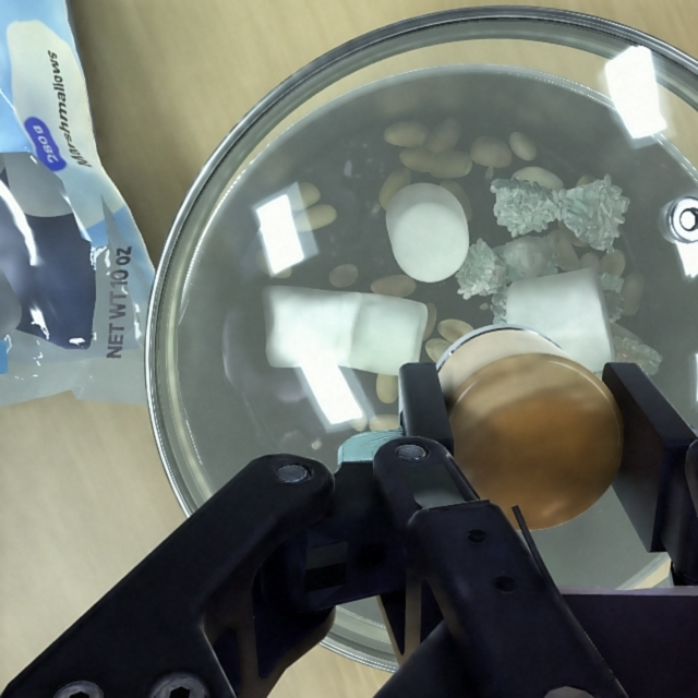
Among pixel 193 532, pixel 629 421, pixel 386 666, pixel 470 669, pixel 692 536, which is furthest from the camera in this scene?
pixel 386 666

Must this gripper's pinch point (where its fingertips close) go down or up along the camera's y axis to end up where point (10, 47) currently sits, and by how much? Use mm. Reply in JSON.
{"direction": "up", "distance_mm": 101}

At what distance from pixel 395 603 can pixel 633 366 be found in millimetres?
70

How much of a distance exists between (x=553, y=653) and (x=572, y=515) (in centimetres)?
8.3

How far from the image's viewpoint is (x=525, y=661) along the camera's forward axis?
79mm

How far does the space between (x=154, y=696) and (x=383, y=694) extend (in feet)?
0.077

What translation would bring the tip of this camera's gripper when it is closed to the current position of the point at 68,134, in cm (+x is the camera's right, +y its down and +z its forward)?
(-12.4, -7.9, 8.7)

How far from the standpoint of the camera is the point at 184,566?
10.1cm

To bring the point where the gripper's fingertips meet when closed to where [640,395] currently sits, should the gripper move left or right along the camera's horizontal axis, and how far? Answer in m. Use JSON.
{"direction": "right", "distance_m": 0.019}

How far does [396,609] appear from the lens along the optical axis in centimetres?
12.7

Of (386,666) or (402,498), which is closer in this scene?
(402,498)

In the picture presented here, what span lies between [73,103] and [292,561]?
0.660ft

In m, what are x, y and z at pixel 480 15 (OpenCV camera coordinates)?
(0.029, -0.073, 0.180)

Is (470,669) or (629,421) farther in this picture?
(629,421)

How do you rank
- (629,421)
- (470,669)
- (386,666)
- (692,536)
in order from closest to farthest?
1. (470,669)
2. (692,536)
3. (629,421)
4. (386,666)

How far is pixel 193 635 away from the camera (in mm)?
90

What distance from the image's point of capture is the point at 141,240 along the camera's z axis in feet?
0.874

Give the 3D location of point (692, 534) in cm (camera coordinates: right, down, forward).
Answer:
(5.3, 2.9, 12.8)

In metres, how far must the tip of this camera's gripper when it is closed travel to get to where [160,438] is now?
0.088

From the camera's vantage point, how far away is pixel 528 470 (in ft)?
0.511

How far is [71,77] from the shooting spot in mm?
267

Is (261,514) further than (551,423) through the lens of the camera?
No

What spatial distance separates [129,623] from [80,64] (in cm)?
23.8

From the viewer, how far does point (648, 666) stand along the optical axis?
0.087 meters

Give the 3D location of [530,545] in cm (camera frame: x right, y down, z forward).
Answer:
(2.0, 2.2, 9.2)

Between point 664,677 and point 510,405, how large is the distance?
0.072m

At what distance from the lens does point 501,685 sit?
77mm
